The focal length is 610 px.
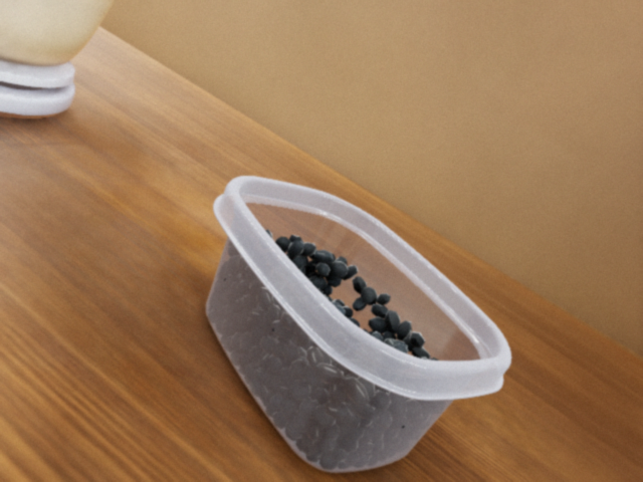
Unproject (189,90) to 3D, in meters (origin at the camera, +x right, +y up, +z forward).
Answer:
(-0.166, 0.189, 0.769)

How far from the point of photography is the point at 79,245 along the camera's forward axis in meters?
0.34

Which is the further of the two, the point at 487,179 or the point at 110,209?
the point at 487,179

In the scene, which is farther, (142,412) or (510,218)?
(510,218)

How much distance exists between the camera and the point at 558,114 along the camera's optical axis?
65.4 cm

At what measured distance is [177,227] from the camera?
42.0 cm

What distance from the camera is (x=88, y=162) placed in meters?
0.45

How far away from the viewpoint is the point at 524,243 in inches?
27.07

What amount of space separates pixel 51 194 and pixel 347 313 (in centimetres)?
19.8

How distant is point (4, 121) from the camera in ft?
1.45

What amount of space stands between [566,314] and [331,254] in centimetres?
40.6

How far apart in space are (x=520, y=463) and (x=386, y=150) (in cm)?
44.7

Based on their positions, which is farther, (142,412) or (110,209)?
(110,209)

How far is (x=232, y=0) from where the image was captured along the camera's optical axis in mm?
779

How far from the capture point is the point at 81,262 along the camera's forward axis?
1.086 ft

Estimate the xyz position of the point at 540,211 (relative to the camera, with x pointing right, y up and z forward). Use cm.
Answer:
(24.1, 3.3, 67.6)

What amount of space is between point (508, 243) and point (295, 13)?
376mm
